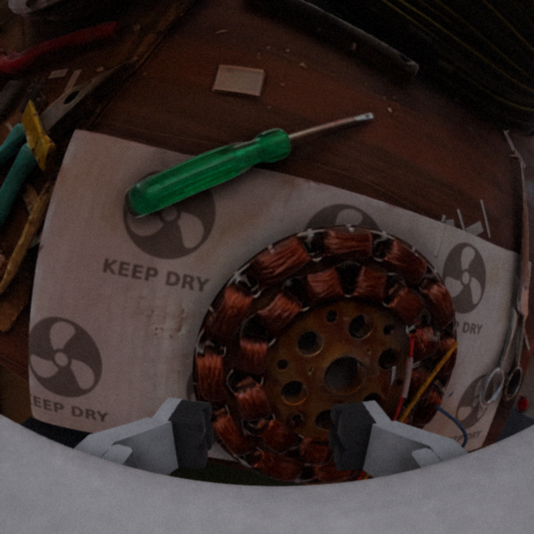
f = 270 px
**Determine the axial distance between the fingertips and the metal scissors @ (523, 270).
Options: 7 mm | 50 mm | 26 mm | 14 mm**
50 mm

**How far ahead of the fingertips, along the approach axis, is the green screwdriver @ (198, 178)?
Options: 26 mm | 54 mm**
26 mm

**Is it an upward or downward move in the gripper's image to point at the paper scrap @ (238, 77)?
Options: down | up**
up

**The teal-handled pliers @ (33, 134) — depth?
Options: 97 mm | 32 mm | 67 mm | 47 mm**
97 mm

**left shift needed to align gripper with the green screwdriver @ (198, 178)?
Options: Yes | No**
Yes

**The paper scrap @ (238, 77) — how far ahead of the fingertips along the approach axis?
Options: 39 mm | 23 mm | 13 mm**
39 mm

